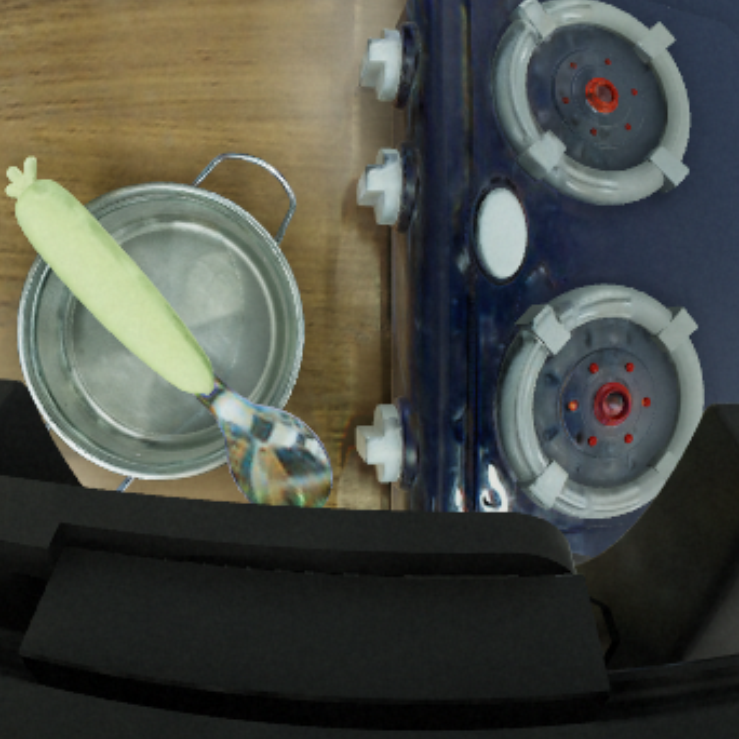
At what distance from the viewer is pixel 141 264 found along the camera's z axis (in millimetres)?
239

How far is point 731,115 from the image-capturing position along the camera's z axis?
0.729ft

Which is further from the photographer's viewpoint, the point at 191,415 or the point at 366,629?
the point at 191,415

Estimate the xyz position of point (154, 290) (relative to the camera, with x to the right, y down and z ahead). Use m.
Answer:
(-0.068, -0.024, 0.200)

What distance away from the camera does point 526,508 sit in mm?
215

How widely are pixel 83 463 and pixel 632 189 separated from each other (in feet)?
0.745

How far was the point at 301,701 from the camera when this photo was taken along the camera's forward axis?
0.028 m

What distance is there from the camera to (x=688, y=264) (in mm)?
221

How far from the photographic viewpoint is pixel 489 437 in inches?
8.35

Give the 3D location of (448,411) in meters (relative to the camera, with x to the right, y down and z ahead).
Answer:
(0.026, 0.014, 0.213)

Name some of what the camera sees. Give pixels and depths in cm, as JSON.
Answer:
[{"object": "utensil", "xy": [122, 294], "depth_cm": 19.5}]

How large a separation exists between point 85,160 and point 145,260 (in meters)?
0.049

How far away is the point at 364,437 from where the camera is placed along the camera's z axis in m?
0.220

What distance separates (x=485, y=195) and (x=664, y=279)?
7.4 cm

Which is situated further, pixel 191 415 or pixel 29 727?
pixel 191 415

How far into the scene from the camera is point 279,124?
0.245 m

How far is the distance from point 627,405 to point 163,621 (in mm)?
206
